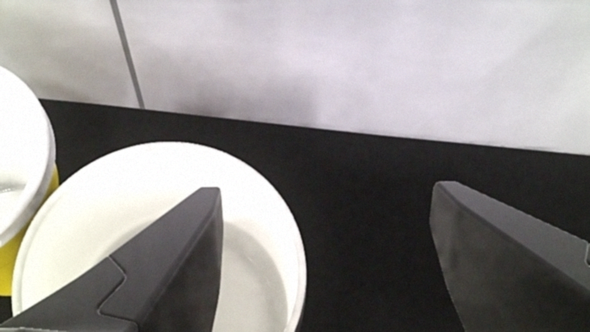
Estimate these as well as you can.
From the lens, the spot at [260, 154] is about 0.275 m away.
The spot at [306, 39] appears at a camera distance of 0.223 m.
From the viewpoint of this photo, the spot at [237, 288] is 0.240 m away.
